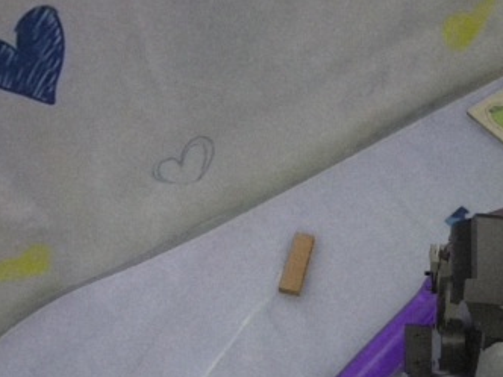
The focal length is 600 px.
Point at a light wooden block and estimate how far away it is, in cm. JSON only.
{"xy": [296, 276], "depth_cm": 68.0}
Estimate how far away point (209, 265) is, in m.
0.723
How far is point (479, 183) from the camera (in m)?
0.727
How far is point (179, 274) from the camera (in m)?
0.723
